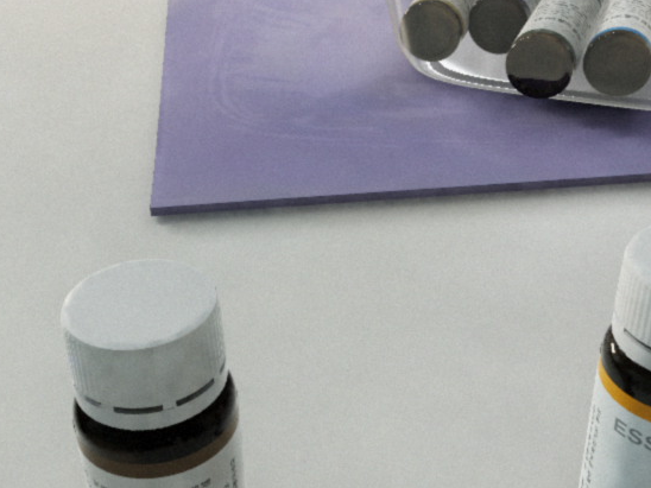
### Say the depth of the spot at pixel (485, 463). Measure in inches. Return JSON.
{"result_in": 8.5}

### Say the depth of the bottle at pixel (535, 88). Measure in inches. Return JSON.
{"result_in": 13.8}

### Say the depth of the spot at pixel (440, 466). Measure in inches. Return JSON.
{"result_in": 8.5}

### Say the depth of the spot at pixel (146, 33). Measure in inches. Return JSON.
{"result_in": 16.9}

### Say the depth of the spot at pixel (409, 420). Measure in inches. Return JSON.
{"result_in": 9.0}

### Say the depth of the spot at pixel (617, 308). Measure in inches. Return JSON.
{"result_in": 5.8}

